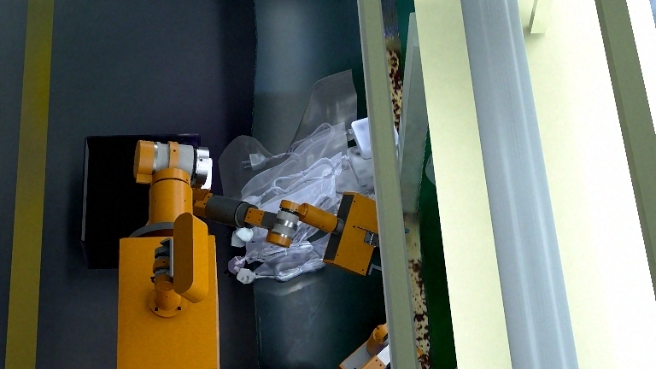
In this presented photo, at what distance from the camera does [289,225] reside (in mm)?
3152

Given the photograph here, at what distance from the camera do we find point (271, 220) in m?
3.174

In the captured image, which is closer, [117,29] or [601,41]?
[601,41]

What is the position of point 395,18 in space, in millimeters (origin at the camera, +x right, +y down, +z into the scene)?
(167, -414, 3845)

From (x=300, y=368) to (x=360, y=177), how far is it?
18.21 inches

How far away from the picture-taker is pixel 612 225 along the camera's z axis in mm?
2805

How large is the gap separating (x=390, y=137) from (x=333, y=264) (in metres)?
0.925

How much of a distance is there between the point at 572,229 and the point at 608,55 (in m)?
0.488

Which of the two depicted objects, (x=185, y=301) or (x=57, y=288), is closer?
(x=185, y=301)

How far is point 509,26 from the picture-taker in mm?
2921

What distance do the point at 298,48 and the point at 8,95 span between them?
119.5 centimetres

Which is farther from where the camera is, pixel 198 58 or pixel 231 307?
pixel 198 58

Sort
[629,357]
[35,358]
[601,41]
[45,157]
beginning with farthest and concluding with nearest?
[45,157] > [35,358] > [601,41] > [629,357]

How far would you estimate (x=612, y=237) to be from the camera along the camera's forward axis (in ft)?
9.160

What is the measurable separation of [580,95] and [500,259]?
462 millimetres

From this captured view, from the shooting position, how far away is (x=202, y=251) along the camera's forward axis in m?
2.576

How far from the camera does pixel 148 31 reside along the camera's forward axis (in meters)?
4.744

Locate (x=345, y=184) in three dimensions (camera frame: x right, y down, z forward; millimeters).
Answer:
(40, 1, 3494)

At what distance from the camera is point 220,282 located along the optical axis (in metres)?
4.256

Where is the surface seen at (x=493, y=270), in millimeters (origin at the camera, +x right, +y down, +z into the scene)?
(294, 153, 2745)

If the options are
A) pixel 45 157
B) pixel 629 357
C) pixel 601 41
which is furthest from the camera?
pixel 45 157

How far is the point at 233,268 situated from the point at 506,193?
2.962 ft

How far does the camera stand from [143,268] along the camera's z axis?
2734 mm
